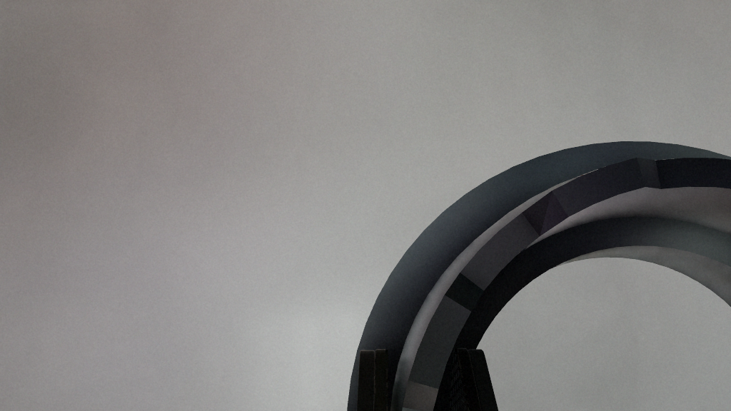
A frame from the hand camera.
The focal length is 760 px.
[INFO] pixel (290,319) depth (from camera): 0.415 metres
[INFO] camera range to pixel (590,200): 0.117 metres
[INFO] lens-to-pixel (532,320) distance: 0.409 metres
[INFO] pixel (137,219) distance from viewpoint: 0.428 metres
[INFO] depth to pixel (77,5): 0.452 metres
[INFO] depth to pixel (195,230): 0.426 metres
